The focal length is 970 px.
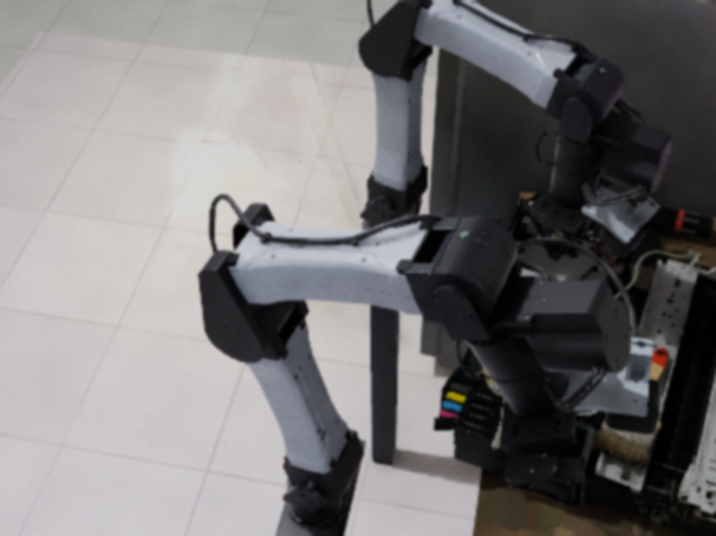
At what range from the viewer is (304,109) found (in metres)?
2.697

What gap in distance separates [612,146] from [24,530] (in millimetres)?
1367

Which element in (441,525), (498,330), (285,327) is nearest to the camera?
(498,330)

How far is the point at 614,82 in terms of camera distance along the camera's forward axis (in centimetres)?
109.3

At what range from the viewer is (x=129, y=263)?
232.9 cm

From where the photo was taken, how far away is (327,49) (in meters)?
2.879

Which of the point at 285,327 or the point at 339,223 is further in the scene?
the point at 339,223

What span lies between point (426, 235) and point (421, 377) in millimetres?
1352

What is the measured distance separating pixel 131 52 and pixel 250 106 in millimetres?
450

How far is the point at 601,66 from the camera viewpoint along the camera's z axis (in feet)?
3.597

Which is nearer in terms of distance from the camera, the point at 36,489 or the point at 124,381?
the point at 36,489

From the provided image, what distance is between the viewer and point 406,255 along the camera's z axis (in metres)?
0.761

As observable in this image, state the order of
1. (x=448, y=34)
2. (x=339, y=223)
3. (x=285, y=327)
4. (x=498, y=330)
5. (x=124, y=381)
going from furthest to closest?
(x=339, y=223)
(x=124, y=381)
(x=448, y=34)
(x=285, y=327)
(x=498, y=330)

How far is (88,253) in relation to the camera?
2.353 metres

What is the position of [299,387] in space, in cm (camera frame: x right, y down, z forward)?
(-5.9, 12.0, 97.4)

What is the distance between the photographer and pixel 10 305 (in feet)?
7.381

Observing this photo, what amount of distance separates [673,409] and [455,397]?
284mm

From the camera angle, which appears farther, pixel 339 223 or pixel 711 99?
pixel 339 223

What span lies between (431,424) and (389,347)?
1.364 ft

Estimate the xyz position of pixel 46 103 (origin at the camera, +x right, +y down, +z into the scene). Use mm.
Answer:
(-874, -463, 2736)

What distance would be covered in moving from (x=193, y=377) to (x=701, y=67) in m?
1.236

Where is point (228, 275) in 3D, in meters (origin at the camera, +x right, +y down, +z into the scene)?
(-0.112, 0.007, 0.848)

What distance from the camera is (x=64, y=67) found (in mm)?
2842
